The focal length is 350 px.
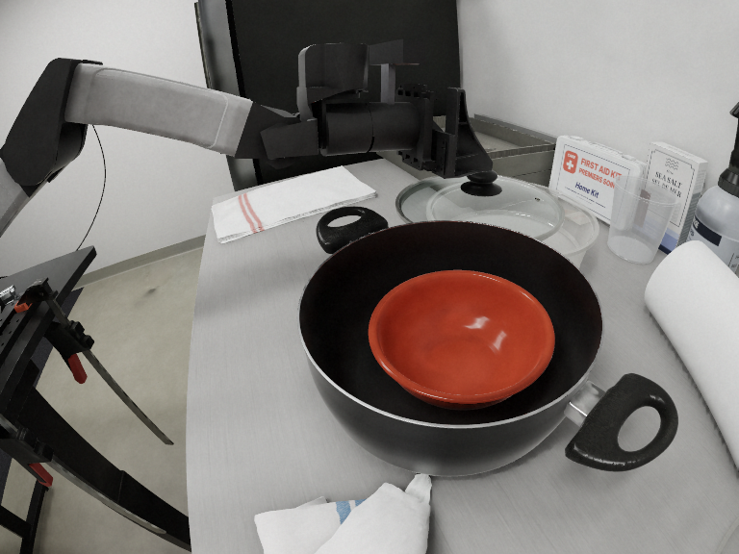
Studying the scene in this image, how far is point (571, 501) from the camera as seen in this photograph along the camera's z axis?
0.662ft

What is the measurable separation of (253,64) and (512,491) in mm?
981

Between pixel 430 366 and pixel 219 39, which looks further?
pixel 219 39

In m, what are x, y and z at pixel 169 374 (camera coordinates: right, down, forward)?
(-1.017, 0.497, 1.541)

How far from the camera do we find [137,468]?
1.093m

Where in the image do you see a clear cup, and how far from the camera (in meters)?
[635,224], 0.406 meters

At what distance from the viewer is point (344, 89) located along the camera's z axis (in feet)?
1.010

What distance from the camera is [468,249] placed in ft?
1.244

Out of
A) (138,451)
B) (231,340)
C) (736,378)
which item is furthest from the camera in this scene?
(138,451)

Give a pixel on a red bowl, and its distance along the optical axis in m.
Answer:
(492, 335), 0.345 m

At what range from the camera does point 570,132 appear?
65.4 cm

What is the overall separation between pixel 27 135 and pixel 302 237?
453 mm

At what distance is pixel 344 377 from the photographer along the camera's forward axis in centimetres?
33.3

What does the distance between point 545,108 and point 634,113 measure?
0.255m

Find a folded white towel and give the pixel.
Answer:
(234, 227)

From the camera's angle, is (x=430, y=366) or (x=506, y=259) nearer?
(x=430, y=366)

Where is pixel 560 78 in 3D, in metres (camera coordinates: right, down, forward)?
(0.427, -0.444, 0.617)

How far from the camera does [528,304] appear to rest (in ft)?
1.025

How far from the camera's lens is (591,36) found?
19.19 inches

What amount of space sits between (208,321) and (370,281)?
0.742 ft
